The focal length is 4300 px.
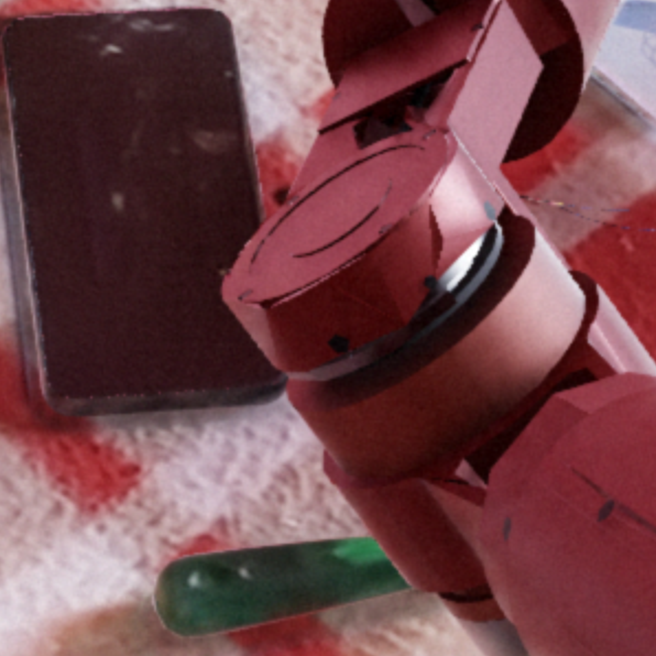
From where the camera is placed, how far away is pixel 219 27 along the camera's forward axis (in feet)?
4.546

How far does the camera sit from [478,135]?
1.001m

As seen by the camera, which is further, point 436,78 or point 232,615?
point 232,615

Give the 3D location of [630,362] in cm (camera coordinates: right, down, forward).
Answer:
(6.9, 0.8, 98.8)

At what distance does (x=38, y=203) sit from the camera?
1.332m

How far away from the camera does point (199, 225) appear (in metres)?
1.330

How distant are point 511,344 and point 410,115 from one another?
0.242ft

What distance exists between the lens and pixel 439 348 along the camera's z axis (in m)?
0.965

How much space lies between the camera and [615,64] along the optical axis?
4.562 feet

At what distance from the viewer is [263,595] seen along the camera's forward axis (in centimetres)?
122.7

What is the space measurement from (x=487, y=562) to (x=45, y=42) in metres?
0.498

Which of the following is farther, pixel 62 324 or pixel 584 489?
pixel 62 324

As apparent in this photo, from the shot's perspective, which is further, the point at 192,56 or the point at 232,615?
the point at 192,56

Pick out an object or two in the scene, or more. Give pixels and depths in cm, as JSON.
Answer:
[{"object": "black smartphone", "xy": [141, 304], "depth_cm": 130.8}, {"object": "green handled screwdriver", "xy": [221, 606], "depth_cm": 122.4}]

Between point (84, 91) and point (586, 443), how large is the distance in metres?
0.513

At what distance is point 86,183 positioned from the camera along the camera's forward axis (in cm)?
133.8

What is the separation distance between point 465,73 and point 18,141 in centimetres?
36.2

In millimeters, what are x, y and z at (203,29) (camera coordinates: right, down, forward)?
(-40, -96, 1384)
